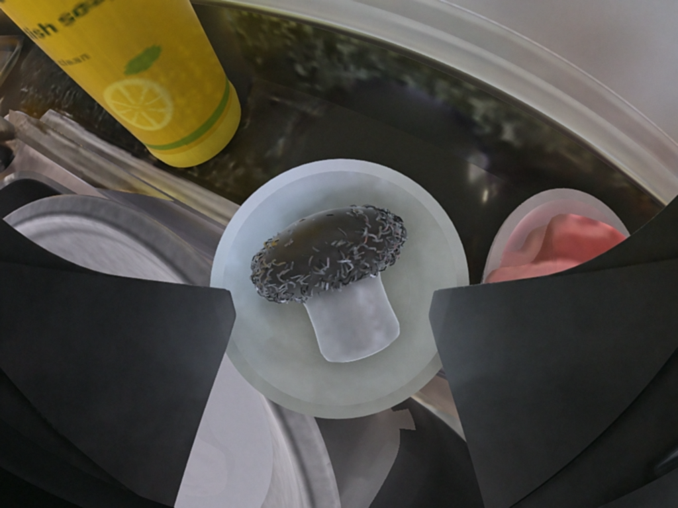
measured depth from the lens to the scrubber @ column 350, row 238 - 11 cm
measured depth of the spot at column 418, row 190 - 13 cm
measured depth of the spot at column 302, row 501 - 14 cm
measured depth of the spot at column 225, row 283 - 13 cm
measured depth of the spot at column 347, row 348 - 12 cm
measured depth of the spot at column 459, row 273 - 12 cm
